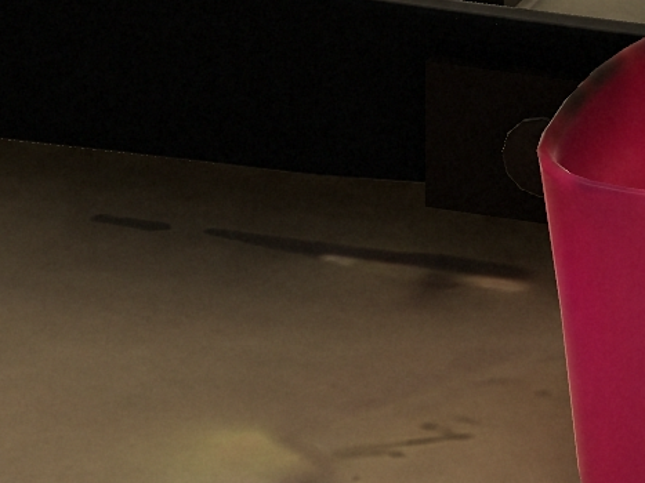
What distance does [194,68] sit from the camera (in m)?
0.86

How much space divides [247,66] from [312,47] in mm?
15

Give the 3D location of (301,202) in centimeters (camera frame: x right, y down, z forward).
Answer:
(-0.4, -0.8, 89.5)

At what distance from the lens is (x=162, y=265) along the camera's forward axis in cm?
86.6

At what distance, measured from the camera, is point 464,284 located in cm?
85.5

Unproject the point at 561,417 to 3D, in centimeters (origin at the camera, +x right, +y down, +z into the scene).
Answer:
(4.3, 3.2, 79.9)

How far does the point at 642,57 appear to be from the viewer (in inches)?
31.02

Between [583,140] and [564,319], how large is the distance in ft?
0.11

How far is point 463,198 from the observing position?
0.84 meters

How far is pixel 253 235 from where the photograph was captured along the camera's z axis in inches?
34.63

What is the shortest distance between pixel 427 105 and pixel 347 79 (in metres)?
0.02

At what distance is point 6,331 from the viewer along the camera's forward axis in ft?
2.75

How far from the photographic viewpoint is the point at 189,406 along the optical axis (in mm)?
806

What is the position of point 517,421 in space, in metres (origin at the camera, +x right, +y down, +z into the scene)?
(0.035, 0.033, 0.798)

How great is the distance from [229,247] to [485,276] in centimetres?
5.3

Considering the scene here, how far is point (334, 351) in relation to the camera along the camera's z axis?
2.714 feet
